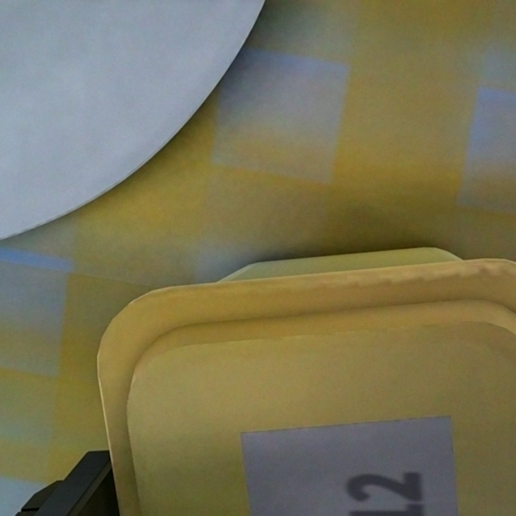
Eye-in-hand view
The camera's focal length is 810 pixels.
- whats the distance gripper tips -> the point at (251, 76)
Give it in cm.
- 8.9cm in a straight line.
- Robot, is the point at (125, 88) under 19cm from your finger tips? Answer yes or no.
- yes
